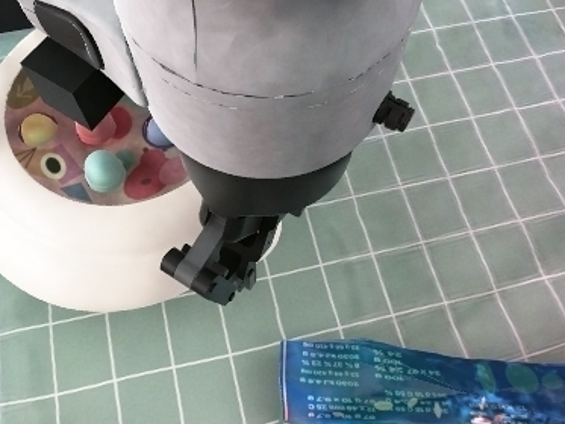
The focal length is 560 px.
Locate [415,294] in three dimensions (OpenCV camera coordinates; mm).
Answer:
(94, 59, 405)

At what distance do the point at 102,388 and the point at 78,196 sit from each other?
13.6cm

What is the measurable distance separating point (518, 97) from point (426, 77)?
78mm

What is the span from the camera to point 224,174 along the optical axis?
0.658 feet

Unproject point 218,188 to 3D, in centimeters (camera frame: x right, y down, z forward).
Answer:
(-2.4, -0.9, 21.4)

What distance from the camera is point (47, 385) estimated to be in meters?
0.368

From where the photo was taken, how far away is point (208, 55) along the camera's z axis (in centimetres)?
13.3

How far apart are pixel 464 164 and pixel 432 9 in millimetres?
158

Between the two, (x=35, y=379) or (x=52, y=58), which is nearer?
(x=52, y=58)

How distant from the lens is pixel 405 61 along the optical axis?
49.1cm

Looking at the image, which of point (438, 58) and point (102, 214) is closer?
point (102, 214)

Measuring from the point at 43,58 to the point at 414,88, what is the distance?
34.4 centimetres

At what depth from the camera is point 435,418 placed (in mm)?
329

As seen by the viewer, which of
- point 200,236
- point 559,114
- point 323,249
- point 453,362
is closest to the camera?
point 200,236

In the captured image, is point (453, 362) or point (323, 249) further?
point (323, 249)

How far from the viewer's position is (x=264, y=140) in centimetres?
16.1

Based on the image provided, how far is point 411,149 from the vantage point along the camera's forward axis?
1.492 ft

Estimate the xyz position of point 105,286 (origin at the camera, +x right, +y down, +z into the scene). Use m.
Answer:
(-0.101, 0.043, 0.316)

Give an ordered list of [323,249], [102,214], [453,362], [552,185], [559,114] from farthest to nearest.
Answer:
[559,114] > [552,185] > [323,249] > [453,362] > [102,214]

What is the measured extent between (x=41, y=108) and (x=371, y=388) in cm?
26.0

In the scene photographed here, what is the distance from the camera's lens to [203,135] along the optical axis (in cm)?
16.6

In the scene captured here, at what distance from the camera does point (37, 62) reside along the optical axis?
0.201 m

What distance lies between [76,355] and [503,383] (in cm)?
27.4
